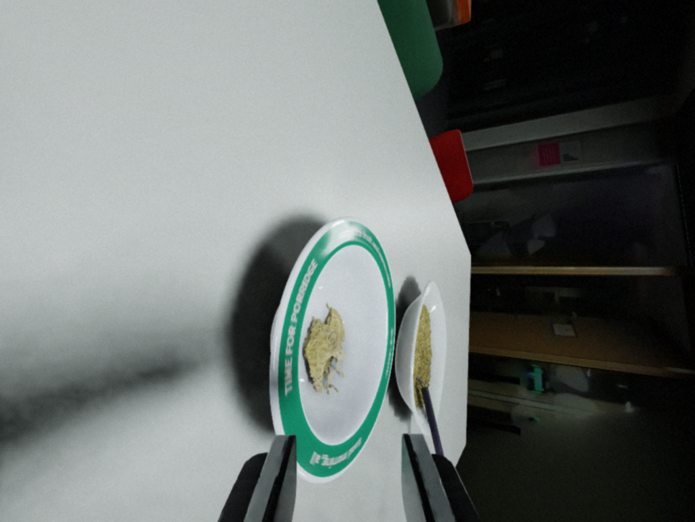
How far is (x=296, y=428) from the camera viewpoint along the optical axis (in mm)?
148

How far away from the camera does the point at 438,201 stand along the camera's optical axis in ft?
2.268

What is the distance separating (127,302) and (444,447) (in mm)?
841

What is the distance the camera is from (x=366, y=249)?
0.224 metres

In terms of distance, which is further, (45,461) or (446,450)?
(446,450)

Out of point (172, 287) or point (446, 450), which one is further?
point (446, 450)

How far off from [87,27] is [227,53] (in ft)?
0.231

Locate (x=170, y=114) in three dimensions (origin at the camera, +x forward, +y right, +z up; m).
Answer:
(0.142, -0.083, 0.069)

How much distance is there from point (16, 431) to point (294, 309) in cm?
10.0

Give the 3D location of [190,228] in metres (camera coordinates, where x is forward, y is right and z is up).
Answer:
(0.150, -0.078, 0.016)

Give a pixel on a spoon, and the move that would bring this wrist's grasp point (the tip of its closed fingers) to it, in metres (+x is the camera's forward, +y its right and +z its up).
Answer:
(430, 416), offset (0.346, 0.122, -0.165)

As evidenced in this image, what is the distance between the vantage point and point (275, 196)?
8.11 inches

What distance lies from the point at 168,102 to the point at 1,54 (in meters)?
0.054

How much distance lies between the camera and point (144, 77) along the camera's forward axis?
13.1 cm

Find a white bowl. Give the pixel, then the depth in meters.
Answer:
(335,251), 0.183 meters

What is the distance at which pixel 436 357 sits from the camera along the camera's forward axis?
53.5 centimetres

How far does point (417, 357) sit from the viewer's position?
433 millimetres

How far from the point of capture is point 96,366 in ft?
0.380

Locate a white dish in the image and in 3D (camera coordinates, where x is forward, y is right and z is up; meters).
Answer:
[412,319], at (0.410, 0.088, -0.079)

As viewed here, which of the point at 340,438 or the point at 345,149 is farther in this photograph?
the point at 345,149
